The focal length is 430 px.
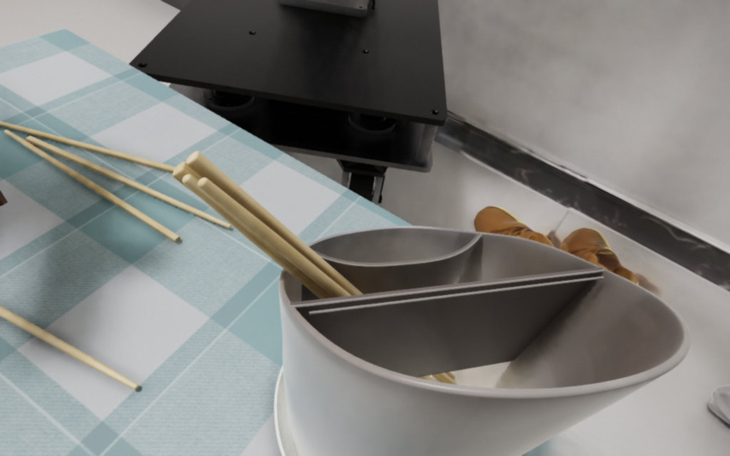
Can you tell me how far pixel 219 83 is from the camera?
2.003 ft

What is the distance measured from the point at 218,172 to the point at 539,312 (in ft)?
0.427

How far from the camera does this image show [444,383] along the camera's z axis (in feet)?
0.278

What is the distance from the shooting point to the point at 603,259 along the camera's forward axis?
81.5cm

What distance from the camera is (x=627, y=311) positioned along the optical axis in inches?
5.45

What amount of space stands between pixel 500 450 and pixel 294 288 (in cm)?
10.7

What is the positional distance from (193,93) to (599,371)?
30.04 inches

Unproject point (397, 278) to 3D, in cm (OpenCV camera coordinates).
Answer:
(1.5, 2.3, 19.3)

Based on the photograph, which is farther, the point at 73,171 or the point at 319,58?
the point at 319,58

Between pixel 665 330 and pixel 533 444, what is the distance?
4.8 centimetres

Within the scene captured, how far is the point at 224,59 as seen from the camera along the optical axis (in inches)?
25.82

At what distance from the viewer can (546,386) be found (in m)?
0.173

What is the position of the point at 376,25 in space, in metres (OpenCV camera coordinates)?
(0.022, -0.387, 0.812)

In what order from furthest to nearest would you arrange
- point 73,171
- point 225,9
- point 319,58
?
point 225,9 → point 319,58 → point 73,171

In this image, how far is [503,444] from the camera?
0.350 ft

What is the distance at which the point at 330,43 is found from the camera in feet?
2.421

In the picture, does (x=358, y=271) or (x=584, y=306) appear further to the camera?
(x=358, y=271)
